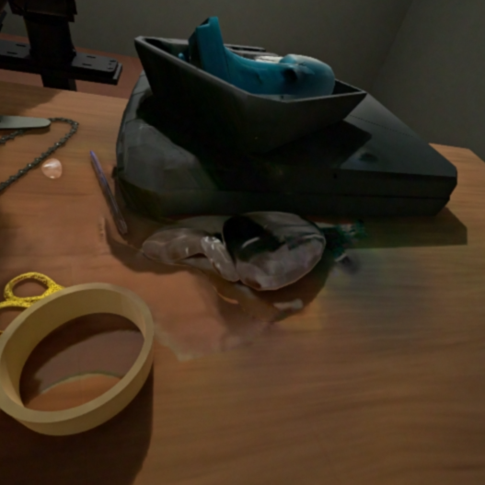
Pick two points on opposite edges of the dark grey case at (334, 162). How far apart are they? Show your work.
True span ~ 44.9 cm
Edge pixels: (116, 139), (457, 175)
Span in pixels = sqrt((457 - 116)**2 + (175 - 139)**2) = 343 px
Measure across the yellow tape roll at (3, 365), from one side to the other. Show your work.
True span ~ 9.0 cm
Edge pixels: (33, 303), (116, 414)
Span in pixels = sqrt((116 - 33)**2 + (414 - 303)**2) = 139 px
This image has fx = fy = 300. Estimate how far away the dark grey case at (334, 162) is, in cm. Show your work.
Depth = focal length * true span / span in pixels = 300 * 44.9 / 343 = 39.3 cm
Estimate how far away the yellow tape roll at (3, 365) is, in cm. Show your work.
Depth = focal length * true span / span in pixels = 300 * 9.0 / 139 = 19.4 cm
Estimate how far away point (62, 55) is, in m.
0.526
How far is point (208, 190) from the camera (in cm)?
33.4
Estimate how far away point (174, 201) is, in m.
0.329
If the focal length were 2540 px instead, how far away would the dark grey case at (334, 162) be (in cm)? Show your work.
Depth = focal length * true span / span in pixels = 2540 * 44.9 / 343 = 332.5 cm
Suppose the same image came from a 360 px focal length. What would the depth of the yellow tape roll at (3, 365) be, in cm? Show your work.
Depth = focal length * true span / span in pixels = 360 * 9.0 / 139 = 23.3 cm
